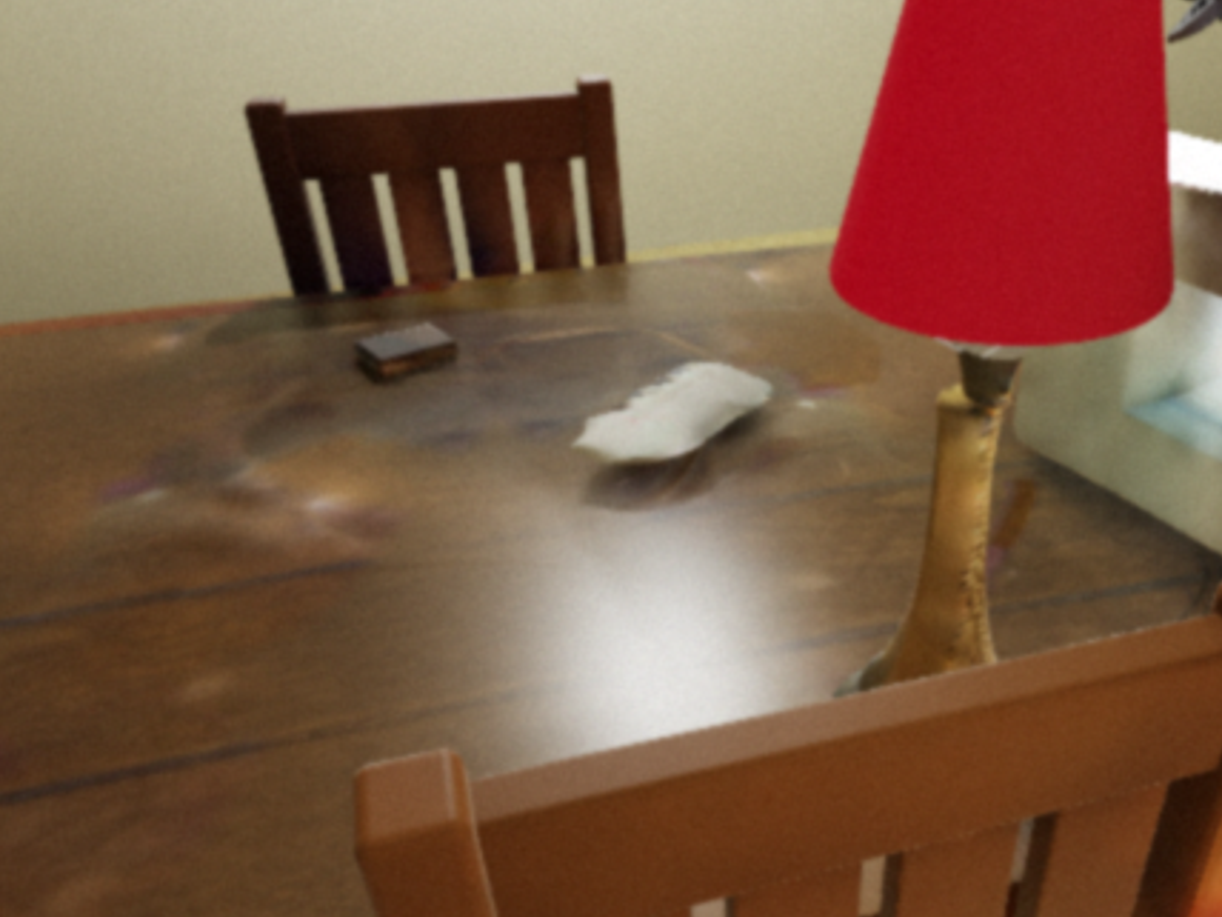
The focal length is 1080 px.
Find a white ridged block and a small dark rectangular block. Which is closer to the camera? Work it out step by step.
White ridged block: pixel (720, 395), depth ~ 103.7 cm
Small dark rectangular block: pixel (378, 349), depth ~ 119.5 cm
Compare the depths: 103.7 < 119.5
Closer to the camera: white ridged block
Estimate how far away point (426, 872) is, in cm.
38.4
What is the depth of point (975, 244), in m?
0.476
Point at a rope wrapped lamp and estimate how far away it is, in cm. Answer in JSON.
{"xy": [969, 144], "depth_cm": 46.4}
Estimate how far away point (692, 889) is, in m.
0.453
